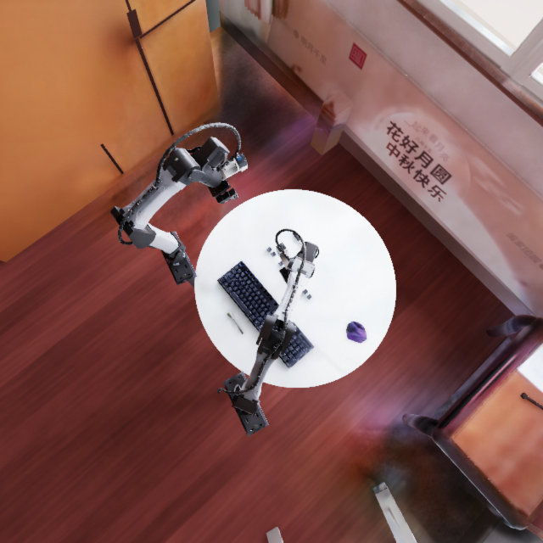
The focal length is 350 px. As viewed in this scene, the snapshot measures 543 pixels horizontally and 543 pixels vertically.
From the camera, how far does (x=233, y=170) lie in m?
1.070

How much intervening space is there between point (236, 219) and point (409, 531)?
1508 millimetres

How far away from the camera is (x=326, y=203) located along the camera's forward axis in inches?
59.39

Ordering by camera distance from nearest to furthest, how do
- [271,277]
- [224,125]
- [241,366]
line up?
[224,125] < [241,366] < [271,277]

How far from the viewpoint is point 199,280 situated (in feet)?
4.605

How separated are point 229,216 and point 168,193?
1.769ft

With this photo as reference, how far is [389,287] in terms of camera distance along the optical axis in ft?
4.696

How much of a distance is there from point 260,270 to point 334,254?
31.2 centimetres

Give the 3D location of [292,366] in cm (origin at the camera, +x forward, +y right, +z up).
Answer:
(133.9, 7.9, -36.2)

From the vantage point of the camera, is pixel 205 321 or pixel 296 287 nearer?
pixel 296 287

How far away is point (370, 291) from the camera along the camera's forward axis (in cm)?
142.4

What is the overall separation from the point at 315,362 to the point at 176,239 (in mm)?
689

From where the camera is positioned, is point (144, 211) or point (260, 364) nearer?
point (144, 211)

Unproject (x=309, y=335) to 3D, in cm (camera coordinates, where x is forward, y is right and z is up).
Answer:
(137.0, 14.6, -24.9)

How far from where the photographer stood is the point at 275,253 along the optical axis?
4.685ft

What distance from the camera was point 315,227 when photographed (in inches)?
58.23

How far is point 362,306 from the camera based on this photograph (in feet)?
4.617
